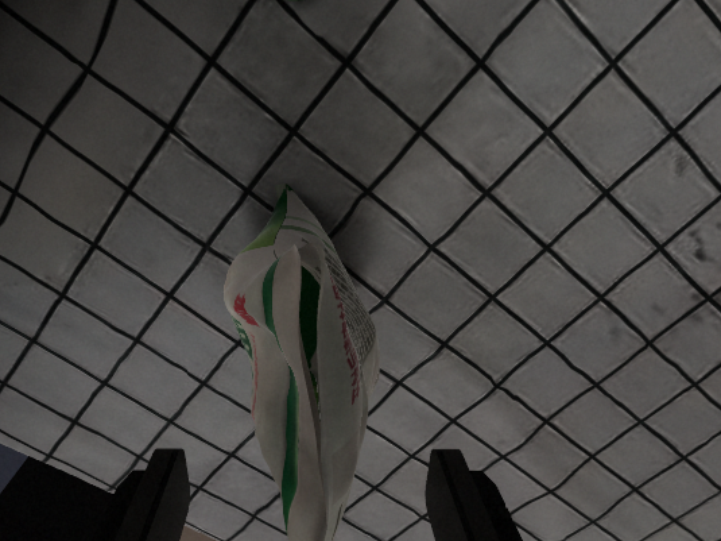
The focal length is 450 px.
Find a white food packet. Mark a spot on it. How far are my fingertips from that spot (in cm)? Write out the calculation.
Where the fingertips would meet: pixel (307, 472), depth ≈ 12.5 cm
White food packet: pixel (333, 340), depth ≈ 11.9 cm
Forward = object depth - fingertip depth = 11.9 - 12.5 = -0.6 cm
Right of the fingertips ≈ 0.7 cm
Down from the fingertips ≈ -3.7 cm
Total distance = sqrt(forward^2 + right^2 + down^2) = sqrt((-0.6)^2 + 0.7^2 + (-3.7)^2) = 3.8 cm
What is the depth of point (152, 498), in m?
0.104
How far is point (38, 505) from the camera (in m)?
0.423
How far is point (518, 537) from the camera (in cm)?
10.0
